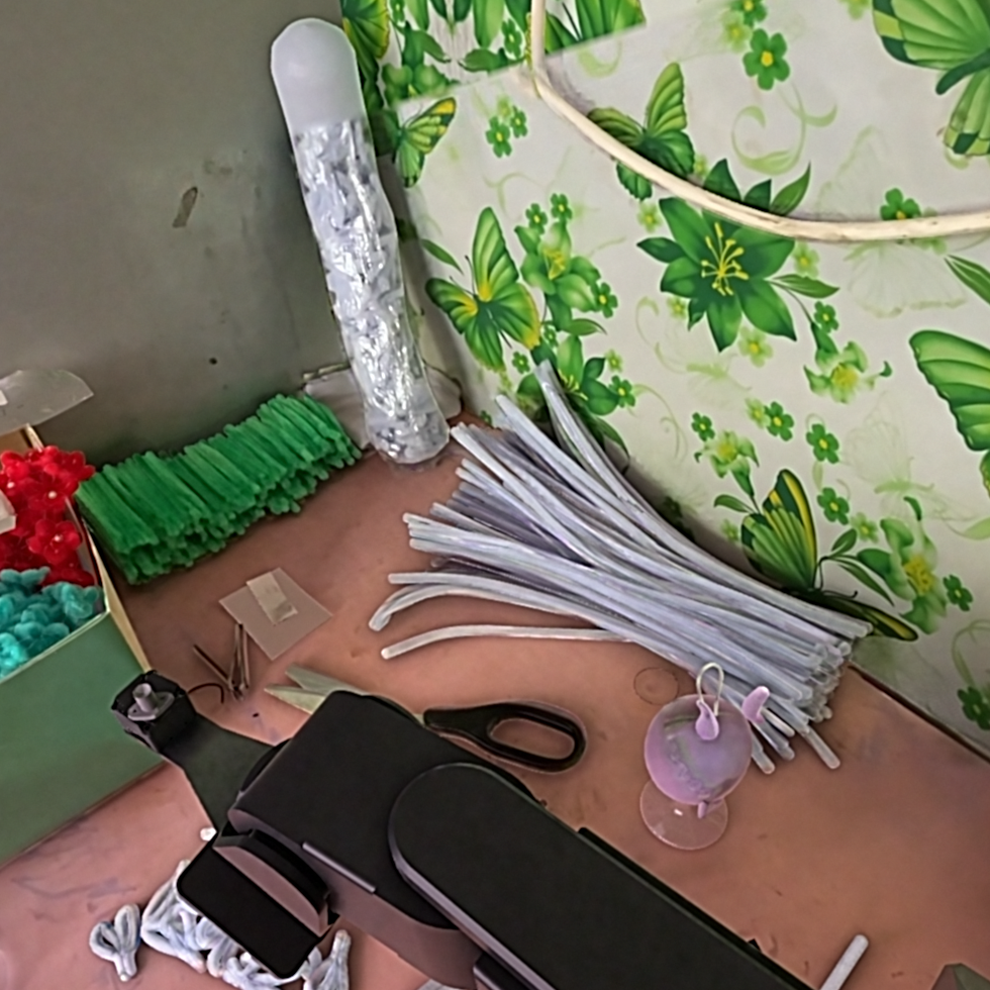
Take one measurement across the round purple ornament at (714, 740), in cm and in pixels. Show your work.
True size ~ 5.1 cm
Opposite edges: (665, 706), (749, 764)
Size in the image = sqrt((749 - 665)**2 + (764 - 706)**2) = 102 px
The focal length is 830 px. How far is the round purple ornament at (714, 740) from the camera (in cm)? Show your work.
Distance = focal length * true size / size in the image = 830 * 5.1 / 102 = 41.5 cm
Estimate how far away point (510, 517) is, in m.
0.656
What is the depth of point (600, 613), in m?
0.572
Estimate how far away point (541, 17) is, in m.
0.457
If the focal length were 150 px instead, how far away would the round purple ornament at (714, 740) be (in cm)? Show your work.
Distance = focal length * true size / size in the image = 150 * 5.1 / 102 = 7.5 cm
